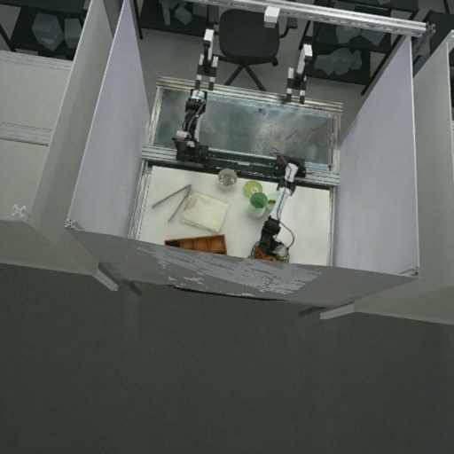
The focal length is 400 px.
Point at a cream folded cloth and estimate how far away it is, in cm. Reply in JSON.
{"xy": [202, 215], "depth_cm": 238.2}
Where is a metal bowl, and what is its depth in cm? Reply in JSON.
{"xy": [227, 184], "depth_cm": 245.7}
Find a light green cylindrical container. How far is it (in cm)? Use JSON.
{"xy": [256, 202], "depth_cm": 243.7}
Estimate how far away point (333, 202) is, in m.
2.524
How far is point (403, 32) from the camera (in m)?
1.684
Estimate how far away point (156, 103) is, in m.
2.599
